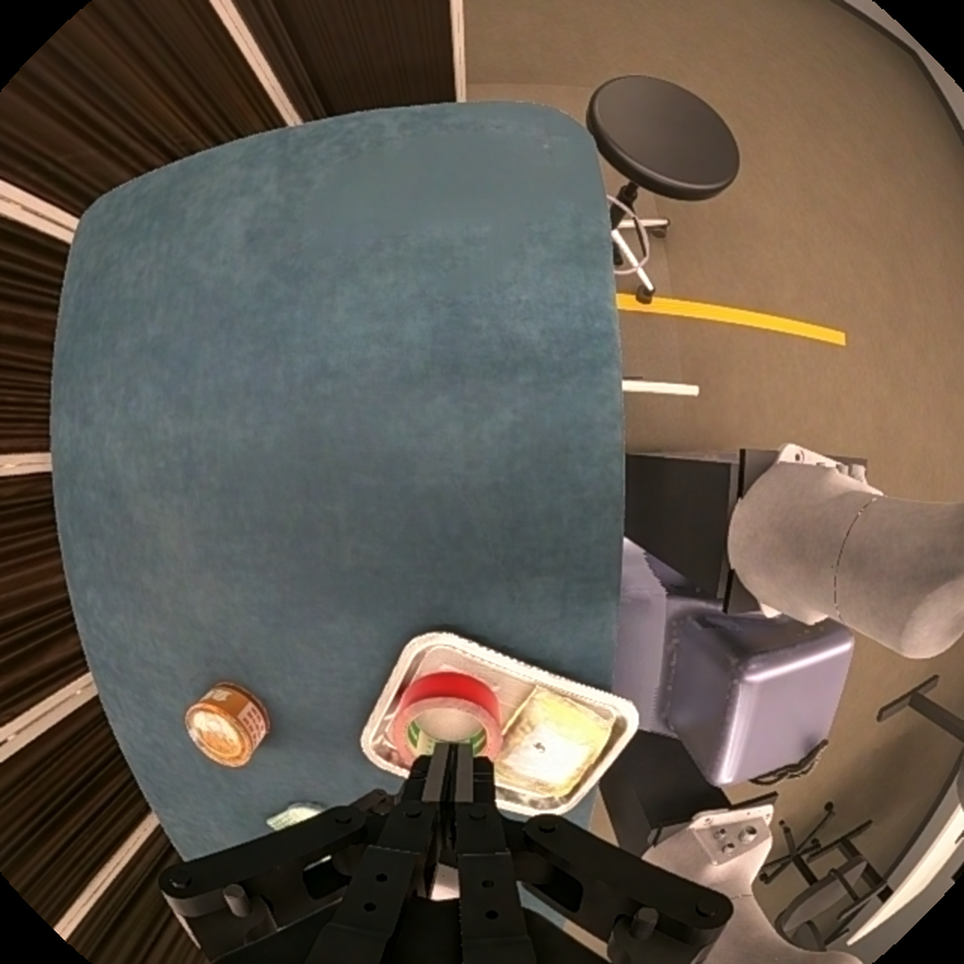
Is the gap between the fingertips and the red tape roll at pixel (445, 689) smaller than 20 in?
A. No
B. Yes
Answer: B
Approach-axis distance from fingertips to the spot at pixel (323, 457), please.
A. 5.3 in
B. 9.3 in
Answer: B
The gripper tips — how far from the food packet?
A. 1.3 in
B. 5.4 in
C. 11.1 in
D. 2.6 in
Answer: C
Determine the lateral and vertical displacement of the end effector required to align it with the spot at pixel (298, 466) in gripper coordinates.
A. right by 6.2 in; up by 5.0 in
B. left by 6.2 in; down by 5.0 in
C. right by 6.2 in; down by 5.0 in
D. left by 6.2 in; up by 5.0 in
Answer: D
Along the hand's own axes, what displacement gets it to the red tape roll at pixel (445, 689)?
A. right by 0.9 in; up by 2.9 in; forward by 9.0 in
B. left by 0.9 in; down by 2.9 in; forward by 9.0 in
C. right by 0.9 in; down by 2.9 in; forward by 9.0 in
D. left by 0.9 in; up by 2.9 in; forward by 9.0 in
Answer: B
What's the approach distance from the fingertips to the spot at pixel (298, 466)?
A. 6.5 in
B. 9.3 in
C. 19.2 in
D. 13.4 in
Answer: B
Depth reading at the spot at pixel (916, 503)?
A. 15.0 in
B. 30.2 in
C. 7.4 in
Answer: C
